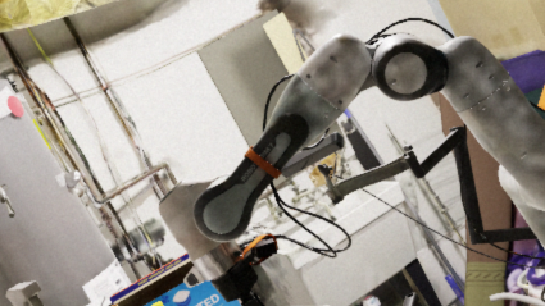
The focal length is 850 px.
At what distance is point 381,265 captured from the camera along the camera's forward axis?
3464 millimetres

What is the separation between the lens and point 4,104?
8.303 feet

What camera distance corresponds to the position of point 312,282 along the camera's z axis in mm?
3319

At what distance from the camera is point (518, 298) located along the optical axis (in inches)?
123.32

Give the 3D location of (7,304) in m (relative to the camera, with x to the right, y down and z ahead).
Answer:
(-0.752, 0.430, 2.453)

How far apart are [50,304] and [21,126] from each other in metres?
0.53

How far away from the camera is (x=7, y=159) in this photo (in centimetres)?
247.7

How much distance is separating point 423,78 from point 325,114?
0.19 metres

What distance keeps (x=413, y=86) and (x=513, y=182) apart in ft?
0.94

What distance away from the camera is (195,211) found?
1.46 m

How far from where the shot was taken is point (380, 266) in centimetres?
346.2

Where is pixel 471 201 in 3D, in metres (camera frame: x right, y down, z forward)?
(0.453, 0.111, 1.917)

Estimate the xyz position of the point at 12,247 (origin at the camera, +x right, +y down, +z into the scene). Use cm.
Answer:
(-73.5, 26.9, 244.5)

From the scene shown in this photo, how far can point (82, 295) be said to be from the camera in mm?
2512

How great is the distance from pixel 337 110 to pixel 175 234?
375 mm

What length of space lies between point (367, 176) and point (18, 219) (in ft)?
3.63

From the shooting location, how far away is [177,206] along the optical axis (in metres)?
1.54
